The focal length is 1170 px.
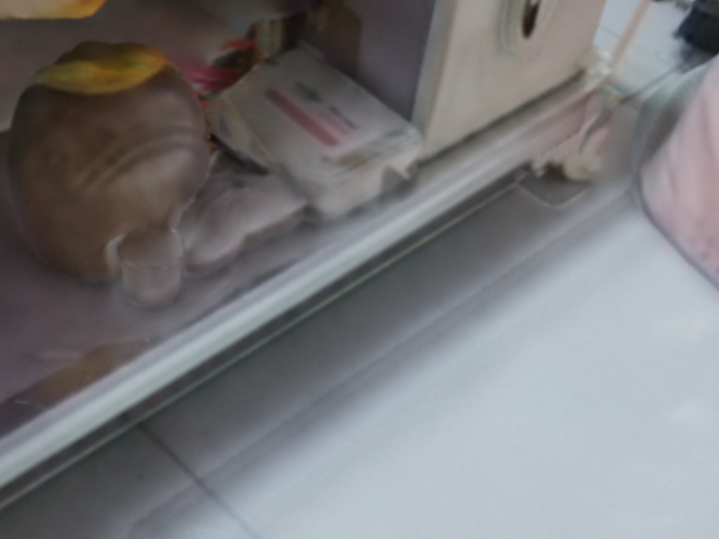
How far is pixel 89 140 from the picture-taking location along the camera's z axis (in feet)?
2.541

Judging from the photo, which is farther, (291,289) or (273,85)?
(273,85)

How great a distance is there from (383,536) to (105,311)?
0.862 ft

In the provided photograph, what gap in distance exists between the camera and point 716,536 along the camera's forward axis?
2.971 ft

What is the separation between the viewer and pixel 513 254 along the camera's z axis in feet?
3.644

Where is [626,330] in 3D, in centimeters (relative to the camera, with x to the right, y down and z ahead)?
(24.0, 5.4, 105.5)

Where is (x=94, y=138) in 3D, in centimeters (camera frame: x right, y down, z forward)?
(-17.6, -8.7, 77.5)

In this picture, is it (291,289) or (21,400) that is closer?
(21,400)

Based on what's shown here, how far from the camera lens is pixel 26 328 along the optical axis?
0.807 m

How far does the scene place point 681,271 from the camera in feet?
3.674

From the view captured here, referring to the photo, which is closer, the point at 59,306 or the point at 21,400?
the point at 21,400

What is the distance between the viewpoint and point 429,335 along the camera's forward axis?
40.30 inches

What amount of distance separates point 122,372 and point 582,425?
38.9cm

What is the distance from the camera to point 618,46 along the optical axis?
4.584ft

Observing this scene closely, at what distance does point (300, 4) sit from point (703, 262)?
451 mm

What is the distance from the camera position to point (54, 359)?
2.592 feet

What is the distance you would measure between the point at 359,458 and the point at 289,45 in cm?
37.6

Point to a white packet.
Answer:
(291, 103)
